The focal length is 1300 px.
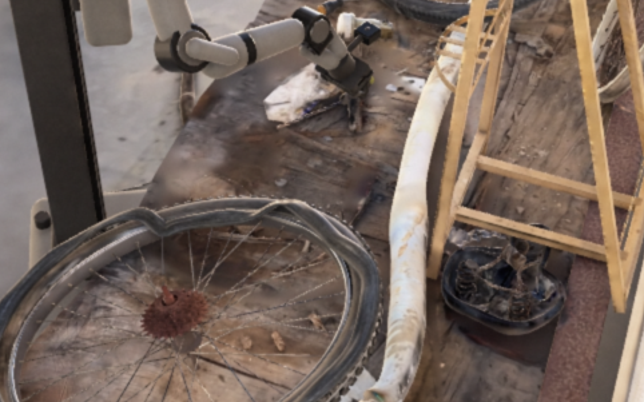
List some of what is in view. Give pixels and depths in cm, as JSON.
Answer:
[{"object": "white wrapped pipe", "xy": [402, 343], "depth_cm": 207.2}, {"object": "dark oval mass", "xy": [495, 294], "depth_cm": 232.3}, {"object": "bicycle wheel", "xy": [162, 322], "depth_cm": 208.7}, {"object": "rusty steel bar", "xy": [568, 349], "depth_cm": 217.9}]

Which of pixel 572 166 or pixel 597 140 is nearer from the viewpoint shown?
pixel 597 140

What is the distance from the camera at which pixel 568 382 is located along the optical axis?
2131 millimetres

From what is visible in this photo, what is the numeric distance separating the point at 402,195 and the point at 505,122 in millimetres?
385

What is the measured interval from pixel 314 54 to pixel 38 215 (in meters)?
0.98

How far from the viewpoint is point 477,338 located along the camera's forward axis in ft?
7.40

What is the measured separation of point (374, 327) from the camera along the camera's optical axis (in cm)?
200.0

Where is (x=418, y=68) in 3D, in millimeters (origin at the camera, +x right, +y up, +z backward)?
(207, 282, -2765)

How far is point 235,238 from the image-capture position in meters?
2.42

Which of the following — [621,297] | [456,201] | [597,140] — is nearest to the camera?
[597,140]

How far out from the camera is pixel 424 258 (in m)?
2.27

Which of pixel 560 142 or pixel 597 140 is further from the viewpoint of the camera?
pixel 560 142

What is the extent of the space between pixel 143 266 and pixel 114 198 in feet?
3.02

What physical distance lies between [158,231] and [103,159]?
137.4 centimetres

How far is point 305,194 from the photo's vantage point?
98.63 inches

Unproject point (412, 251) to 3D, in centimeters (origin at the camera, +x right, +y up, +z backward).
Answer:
(15.7, -8.9, -226.0)

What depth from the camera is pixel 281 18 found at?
288.1cm

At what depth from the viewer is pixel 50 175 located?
2.85 metres
